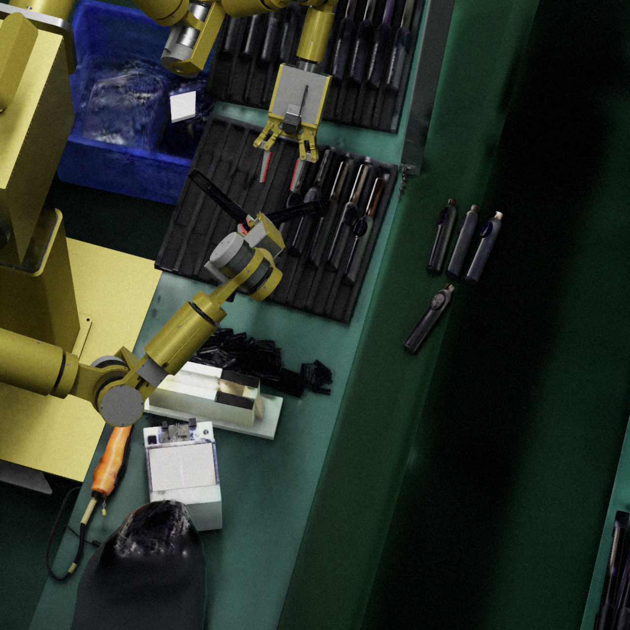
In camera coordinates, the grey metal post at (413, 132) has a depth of 4.36 m.
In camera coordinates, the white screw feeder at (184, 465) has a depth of 4.09 m.
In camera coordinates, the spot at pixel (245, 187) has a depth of 4.46 m.
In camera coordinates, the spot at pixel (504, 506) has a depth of 4.24 m.
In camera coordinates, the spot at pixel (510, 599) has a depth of 4.17 m.
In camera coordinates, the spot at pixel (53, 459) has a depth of 4.74 m.
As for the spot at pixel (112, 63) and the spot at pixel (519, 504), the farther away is the spot at pixel (112, 63).
